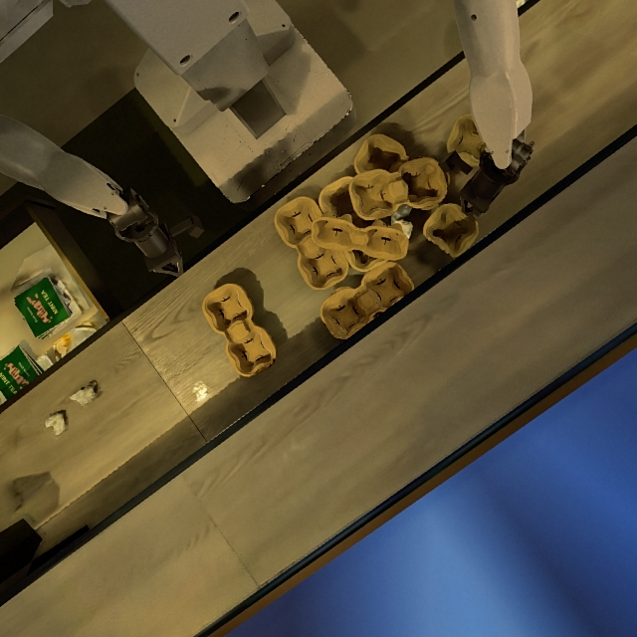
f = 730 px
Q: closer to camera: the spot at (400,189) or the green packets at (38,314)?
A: The spot at (400,189).
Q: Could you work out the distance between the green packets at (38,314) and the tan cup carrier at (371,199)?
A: About 0.95 metres.
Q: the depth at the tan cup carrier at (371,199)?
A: About 1.66 metres.
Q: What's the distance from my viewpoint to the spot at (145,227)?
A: About 1.46 metres.
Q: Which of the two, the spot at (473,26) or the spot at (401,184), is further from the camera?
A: The spot at (401,184).
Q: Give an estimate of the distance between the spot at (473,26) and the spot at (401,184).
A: About 0.42 metres.
